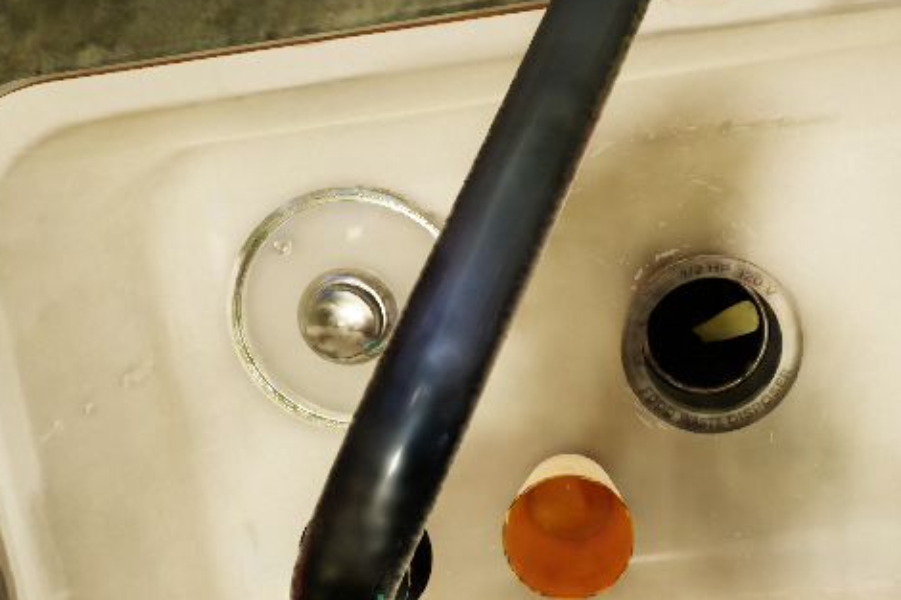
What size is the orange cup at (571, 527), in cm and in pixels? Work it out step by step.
Actual size ≈ 8.0 cm
Edges: (519, 580), (613, 487)
Apparent size = sqrt((613 - 519)^2 + (580 - 487)^2) = 132 px
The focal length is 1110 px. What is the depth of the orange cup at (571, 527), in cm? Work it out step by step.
Depth = focal length * actual size / apparent size = 1110 * 8.0 / 132 = 67.3 cm
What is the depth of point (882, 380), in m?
0.701
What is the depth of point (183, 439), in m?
0.687
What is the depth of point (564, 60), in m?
0.243
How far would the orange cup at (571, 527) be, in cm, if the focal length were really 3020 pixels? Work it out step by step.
Depth = focal length * actual size / apparent size = 3020 * 8.0 / 132 = 183.0 cm
